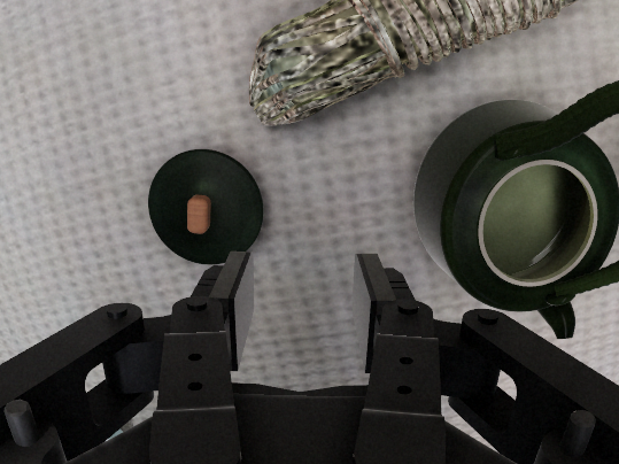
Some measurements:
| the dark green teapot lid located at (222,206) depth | 24 cm |
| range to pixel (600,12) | 21 cm |
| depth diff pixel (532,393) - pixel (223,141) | -16 cm |
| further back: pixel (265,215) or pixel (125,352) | pixel (265,215) |
